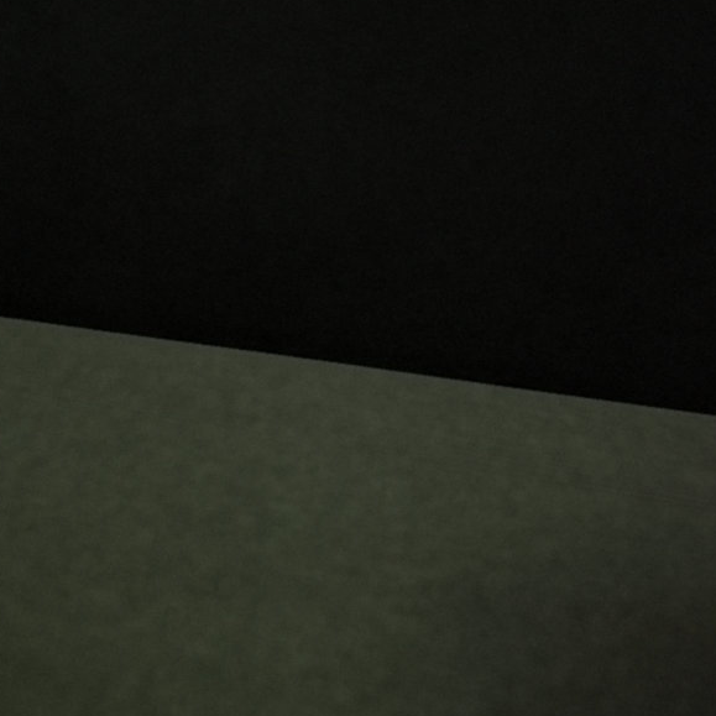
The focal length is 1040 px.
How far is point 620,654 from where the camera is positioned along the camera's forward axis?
220mm

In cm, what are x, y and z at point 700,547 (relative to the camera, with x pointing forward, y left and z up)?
(23.9, -7.7, -4.3)

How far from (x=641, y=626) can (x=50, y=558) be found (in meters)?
0.128

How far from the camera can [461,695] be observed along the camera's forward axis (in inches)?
8.27

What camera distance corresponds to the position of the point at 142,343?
0.262 meters

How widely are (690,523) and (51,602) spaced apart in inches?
5.67

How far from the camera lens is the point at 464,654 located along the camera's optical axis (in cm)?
21.6

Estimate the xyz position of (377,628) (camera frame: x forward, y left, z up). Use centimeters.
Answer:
(21.8, -0.4, -5.7)

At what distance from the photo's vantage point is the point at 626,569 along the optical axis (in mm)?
233

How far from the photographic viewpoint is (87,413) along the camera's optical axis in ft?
0.807

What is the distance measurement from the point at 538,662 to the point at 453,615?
0.065ft

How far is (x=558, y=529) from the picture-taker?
23.8cm

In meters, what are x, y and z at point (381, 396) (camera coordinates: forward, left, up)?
(0.258, -0.006, -0.010)

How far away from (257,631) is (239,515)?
2.8 centimetres

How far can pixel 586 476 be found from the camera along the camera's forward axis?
248 mm

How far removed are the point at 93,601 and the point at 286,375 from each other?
7.5 cm

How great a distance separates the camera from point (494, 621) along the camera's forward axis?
0.727ft

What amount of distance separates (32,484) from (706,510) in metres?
0.155
